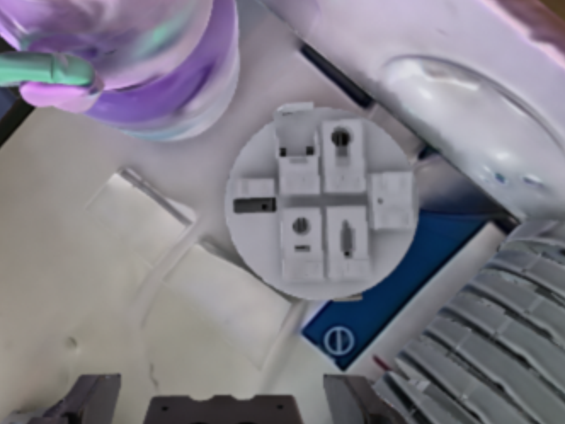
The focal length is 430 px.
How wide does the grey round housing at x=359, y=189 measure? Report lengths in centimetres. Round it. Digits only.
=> 10
